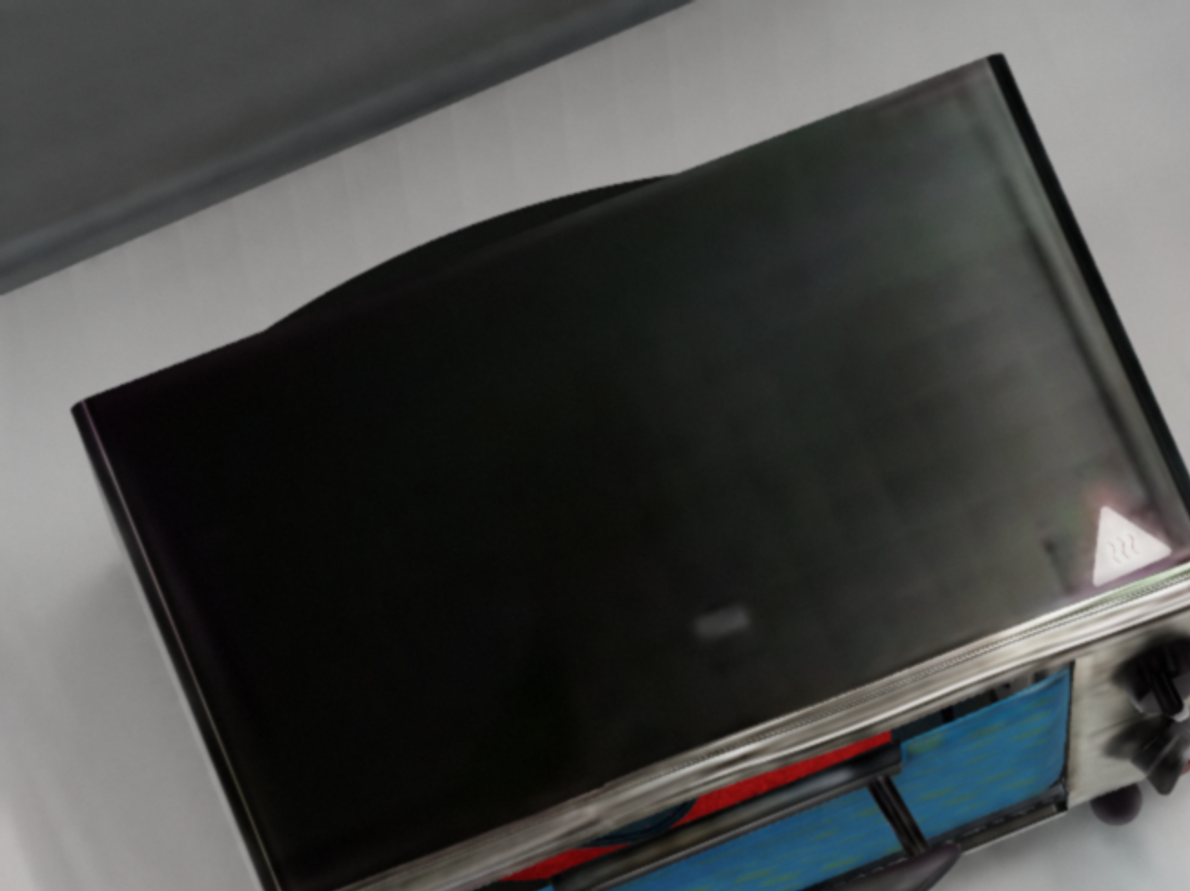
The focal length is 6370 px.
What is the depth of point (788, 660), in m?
2.318
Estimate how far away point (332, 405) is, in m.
2.331
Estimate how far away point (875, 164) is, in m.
2.359
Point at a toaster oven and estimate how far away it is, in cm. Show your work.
Pixel: (549, 596)
Opposite edges: (208, 771), (1153, 392)
Size in pixels = √((1153 - 208)² + (771 - 392)²) = 1018 px
True size ≈ 37.3 cm
Depth = focal length · true size / size in pixels = 6370 · 37.3 / 1018 = 233.4 cm
